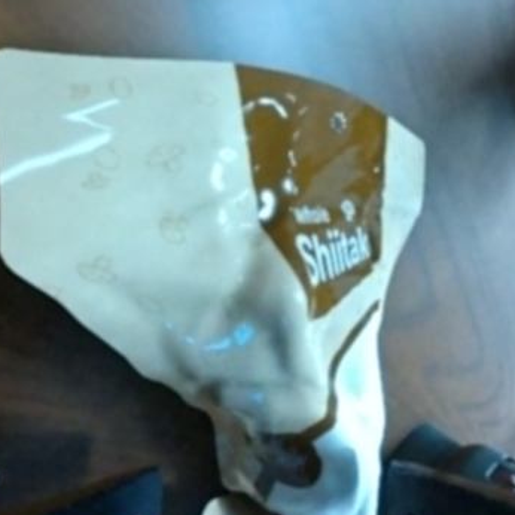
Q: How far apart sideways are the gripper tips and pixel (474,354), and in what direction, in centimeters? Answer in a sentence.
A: The left-right offset of pixel (474,354) with respect to the end effector is 17.9 cm to the right.
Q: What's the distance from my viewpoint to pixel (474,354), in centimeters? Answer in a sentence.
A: The distance from the camera to pixel (474,354) is 24.9 cm.
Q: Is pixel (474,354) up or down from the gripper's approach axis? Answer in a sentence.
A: To aim directly at pixel (474,354), the end effector must shift, in its own frame, down.
